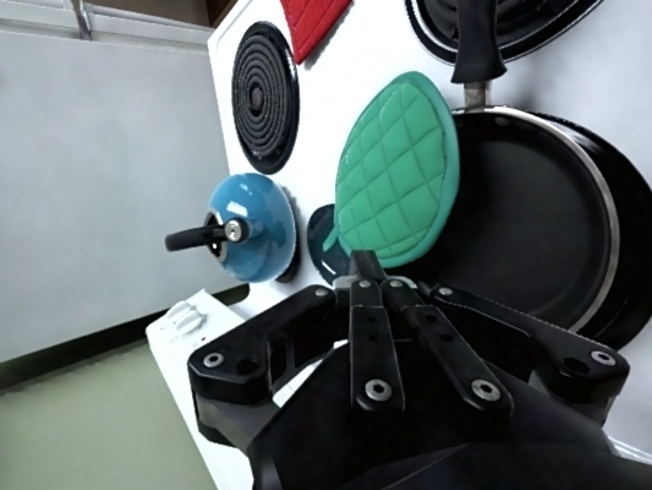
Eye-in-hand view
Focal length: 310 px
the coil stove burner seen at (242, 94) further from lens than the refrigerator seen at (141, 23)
No.
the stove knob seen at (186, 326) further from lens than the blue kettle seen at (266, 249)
Yes.
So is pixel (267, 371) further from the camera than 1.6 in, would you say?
Yes.
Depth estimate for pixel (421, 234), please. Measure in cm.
That's 27.7 cm.
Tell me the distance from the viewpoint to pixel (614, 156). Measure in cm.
The camera is 21.8 cm from pixel (614, 156).
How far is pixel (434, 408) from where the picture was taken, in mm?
Looks like 76 mm.
